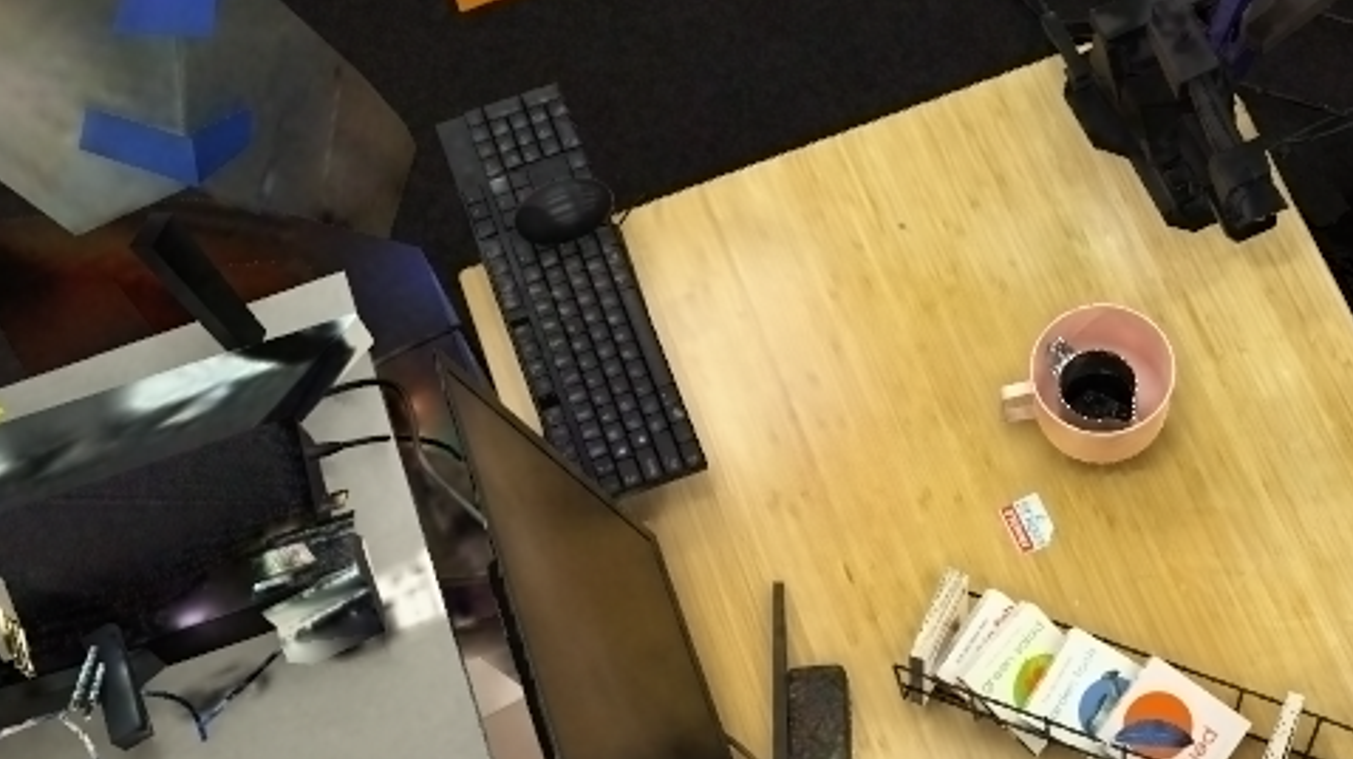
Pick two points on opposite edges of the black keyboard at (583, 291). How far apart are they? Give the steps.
Real size ≈ 12.7 cm
Edge pixels: (504, 323), (633, 272)
Size in the image = √((633 - 504)² + (323 - 272)²) = 139 px
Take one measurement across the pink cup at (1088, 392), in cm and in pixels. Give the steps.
Real size ≈ 13.8 cm
Edge pixels: (1059, 449), (1132, 310)
Size in the image = √((1132 - 1059)² + (449 - 310)²) = 157 px
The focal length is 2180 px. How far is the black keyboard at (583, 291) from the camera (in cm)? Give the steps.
Distance = focal length · real size / size in the image = 2180 · 12.7 / 139 = 199.2 cm
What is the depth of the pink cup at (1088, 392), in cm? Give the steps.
Distance = focal length · real size / size in the image = 2180 · 13.8 / 157 = 191.6 cm
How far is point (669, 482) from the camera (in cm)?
198.4
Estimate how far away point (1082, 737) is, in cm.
182.1
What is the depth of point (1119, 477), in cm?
194.3
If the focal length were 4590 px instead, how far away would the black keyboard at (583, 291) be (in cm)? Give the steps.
Distance = focal length · real size / size in the image = 4590 · 12.7 / 139 = 419.4 cm
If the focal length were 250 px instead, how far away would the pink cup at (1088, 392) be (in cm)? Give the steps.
Distance = focal length · real size / size in the image = 250 · 13.8 / 157 = 22.0 cm
